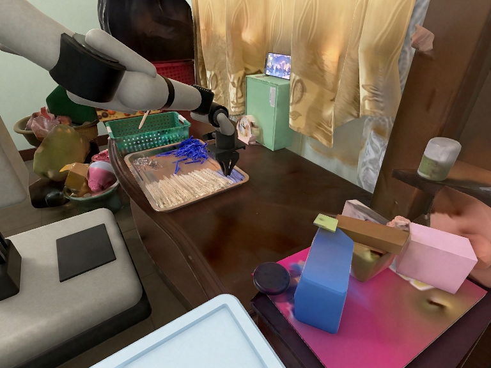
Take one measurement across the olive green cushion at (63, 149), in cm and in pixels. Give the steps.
Physical span ≈ 29.2 cm
Opposite edges: (44, 179), (76, 131)
Apparent span = sqrt((76 - 44)^2 + (179 - 131)^2) = 58 px
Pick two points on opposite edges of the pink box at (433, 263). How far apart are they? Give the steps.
Physical span ≈ 8.5 cm
Opposite edges: (426, 284), (446, 232)
Apparent span = sqrt((446 - 426)^2 + (284 - 232)^2) = 56 px
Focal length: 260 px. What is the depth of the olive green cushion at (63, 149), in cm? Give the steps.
Distance = focal length * physical span / apparent span = 260 * 29.2 / 58 = 130.9 cm
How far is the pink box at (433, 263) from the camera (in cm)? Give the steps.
Distance = focal length * physical span / apparent span = 260 * 8.5 / 56 = 39.5 cm
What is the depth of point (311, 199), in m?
0.735
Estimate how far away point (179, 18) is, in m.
1.279
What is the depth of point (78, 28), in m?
1.645
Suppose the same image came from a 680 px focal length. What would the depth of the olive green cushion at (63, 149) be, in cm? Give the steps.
Distance = focal length * physical span / apparent span = 680 * 29.2 / 58 = 342.3 cm
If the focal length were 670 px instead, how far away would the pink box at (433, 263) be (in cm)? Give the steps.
Distance = focal length * physical span / apparent span = 670 * 8.5 / 56 = 101.7 cm
